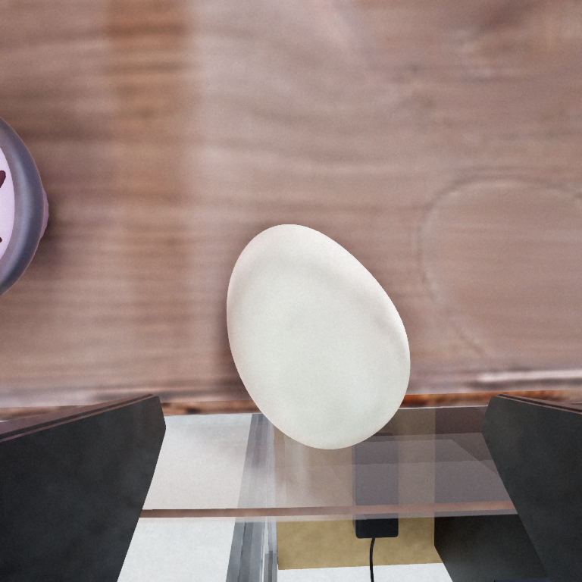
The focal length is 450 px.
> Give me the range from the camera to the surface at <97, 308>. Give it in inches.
5.0
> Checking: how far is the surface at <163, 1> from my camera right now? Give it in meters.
0.120
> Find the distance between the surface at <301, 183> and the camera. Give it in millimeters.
126
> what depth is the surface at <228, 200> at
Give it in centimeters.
12.6
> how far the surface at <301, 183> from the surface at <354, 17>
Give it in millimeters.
46
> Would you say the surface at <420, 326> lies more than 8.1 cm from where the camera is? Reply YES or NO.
YES.
